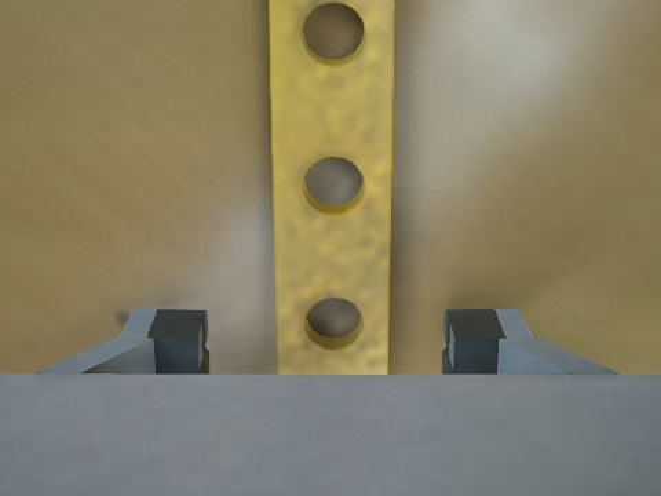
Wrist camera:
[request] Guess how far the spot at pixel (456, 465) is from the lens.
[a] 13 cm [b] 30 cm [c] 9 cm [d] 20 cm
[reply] [a]
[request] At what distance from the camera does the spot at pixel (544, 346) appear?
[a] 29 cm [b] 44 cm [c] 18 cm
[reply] [c]
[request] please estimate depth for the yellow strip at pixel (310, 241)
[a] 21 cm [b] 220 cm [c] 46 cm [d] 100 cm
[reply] [a]
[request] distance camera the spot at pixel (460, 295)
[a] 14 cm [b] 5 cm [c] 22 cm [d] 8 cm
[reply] [c]
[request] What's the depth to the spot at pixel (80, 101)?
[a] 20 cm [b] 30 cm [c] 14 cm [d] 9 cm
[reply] [a]
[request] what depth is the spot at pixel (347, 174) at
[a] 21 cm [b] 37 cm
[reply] [a]
